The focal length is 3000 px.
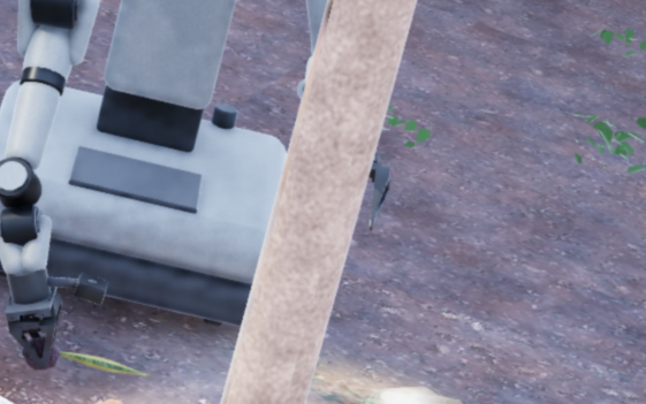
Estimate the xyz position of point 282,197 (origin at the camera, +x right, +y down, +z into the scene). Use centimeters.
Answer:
(-4.9, -0.6, 367.6)

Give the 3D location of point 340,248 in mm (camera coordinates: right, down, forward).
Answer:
(21, 57, 3689)

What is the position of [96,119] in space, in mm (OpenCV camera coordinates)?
(-363, -133, 4810)

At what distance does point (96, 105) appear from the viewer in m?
4.866

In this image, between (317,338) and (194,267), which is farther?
(194,267)

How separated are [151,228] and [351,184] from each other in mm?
923

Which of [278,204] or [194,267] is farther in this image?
[194,267]

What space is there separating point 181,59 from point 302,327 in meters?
0.973

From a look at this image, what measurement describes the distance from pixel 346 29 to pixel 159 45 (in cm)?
104.7

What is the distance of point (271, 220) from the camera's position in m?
3.702

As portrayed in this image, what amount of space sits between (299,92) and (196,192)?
25.2 centimetres

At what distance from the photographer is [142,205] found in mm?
4537

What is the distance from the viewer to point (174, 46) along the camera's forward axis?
4584mm

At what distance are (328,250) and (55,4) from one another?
82.1 cm

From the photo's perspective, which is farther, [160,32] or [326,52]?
[160,32]

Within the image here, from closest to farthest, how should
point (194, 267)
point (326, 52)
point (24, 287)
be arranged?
point (326, 52) → point (24, 287) → point (194, 267)

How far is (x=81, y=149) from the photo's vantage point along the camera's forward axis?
15.286 ft

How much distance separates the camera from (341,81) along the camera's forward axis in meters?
3.594

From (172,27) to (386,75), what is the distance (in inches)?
40.20

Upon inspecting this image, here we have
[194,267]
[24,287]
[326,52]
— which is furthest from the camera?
[194,267]

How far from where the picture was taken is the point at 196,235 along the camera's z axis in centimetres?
452.9

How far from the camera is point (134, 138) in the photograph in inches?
187.61

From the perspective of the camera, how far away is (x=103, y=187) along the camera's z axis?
4542mm
